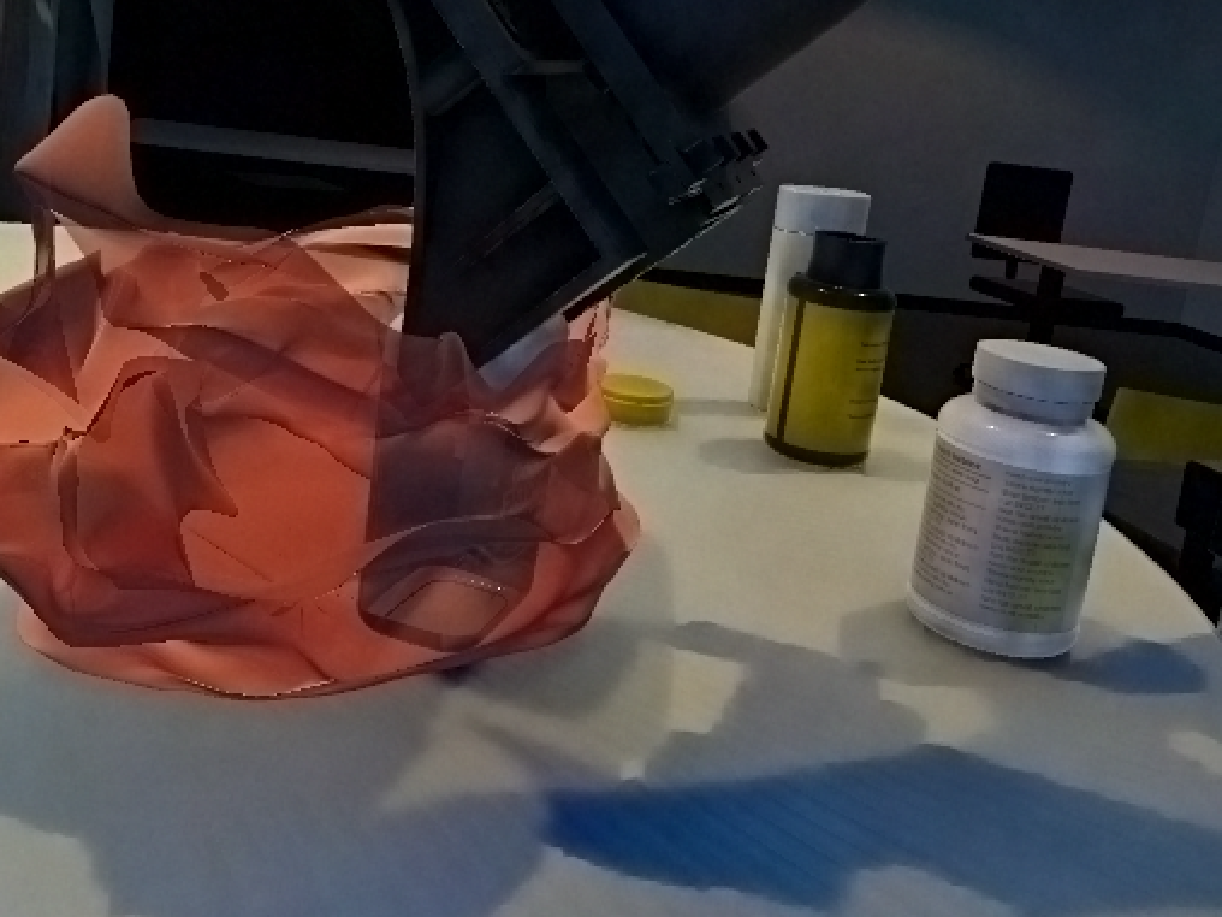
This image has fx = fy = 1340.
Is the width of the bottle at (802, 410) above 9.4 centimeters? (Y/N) N
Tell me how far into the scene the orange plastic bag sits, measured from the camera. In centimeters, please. 28.3 centimeters
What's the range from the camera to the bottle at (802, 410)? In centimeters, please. 61.3 centimeters
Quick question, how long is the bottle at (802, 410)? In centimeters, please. 11.0 centimeters
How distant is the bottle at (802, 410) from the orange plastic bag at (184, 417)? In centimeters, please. 39.1 centimeters
